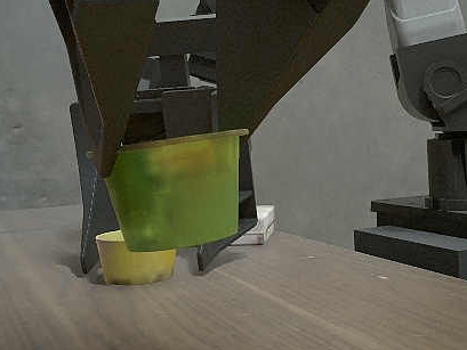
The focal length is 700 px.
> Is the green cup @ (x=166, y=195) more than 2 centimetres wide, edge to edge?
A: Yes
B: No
A
